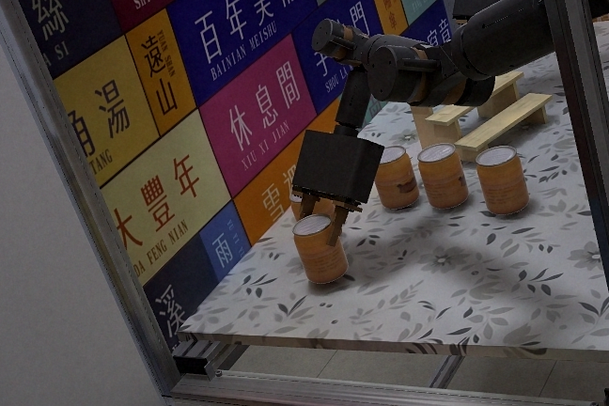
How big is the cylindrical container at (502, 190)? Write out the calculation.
Actual size ≈ 10.5 cm
Edges: (494, 147), (510, 214)
Apparent size = √((510 − 494)² + (214 − 147)²) = 69 px
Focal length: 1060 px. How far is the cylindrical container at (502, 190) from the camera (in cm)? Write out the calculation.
Distance = focal length × actual size ÷ apparent size = 1060 × 10.5 ÷ 69 = 161.3 cm
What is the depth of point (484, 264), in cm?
148.7
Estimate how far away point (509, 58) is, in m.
1.099
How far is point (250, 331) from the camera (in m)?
1.534
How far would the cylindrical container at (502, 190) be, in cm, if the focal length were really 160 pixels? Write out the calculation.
Distance = focal length × actual size ÷ apparent size = 160 × 10.5 ÷ 69 = 24.3 cm
